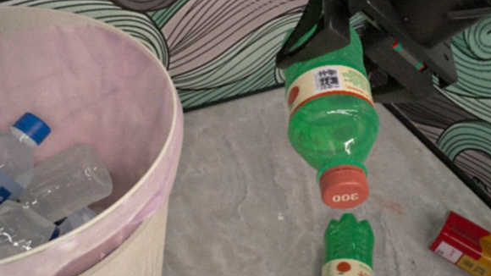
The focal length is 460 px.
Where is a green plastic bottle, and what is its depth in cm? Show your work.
Position in the image: (321, 129)
Edges: (287, 118), (372, 98)
Apparent span = √((372 - 287)² + (118 - 98)²) = 87 px
True span ≈ 5.8 cm
Depth = focal length × true span / apparent span = 460 × 5.8 / 87 = 30.7 cm
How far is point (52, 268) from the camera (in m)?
0.264
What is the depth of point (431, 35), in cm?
28.6
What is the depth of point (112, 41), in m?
0.406
